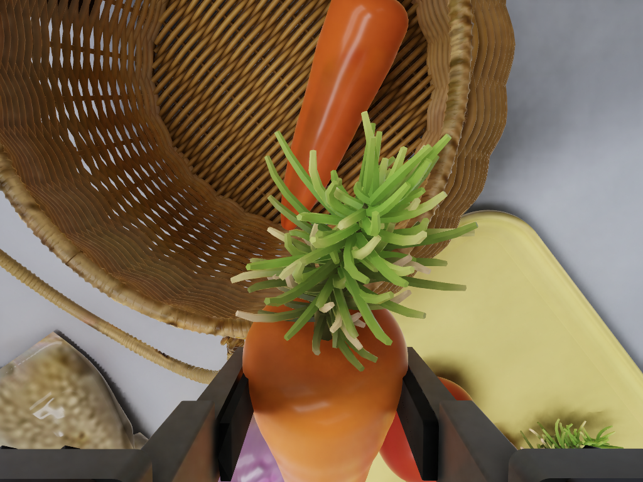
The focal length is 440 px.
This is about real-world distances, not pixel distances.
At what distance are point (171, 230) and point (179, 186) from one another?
0.129 feet

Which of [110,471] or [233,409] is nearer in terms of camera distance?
[110,471]

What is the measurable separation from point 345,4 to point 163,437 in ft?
0.719

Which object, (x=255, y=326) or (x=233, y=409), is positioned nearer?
(x=233, y=409)

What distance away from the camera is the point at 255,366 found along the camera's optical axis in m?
0.108

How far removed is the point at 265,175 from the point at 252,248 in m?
0.051

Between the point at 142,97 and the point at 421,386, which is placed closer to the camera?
the point at 421,386

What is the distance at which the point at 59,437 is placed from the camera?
0.348m

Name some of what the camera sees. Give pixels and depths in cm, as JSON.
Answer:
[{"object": "orange carrot", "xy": [314, 343], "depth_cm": 9.6}]

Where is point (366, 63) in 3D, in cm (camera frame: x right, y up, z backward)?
(2.4, 9.4, -23.4)

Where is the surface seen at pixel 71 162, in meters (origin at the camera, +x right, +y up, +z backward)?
(-0.133, 0.041, -0.236)

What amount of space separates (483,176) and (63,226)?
0.185 meters

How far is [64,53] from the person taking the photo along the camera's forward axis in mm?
241

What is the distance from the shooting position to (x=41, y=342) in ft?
1.192

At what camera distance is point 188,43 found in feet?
0.915

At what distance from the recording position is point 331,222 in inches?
3.51

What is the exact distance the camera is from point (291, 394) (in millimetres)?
102

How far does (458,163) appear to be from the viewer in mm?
176
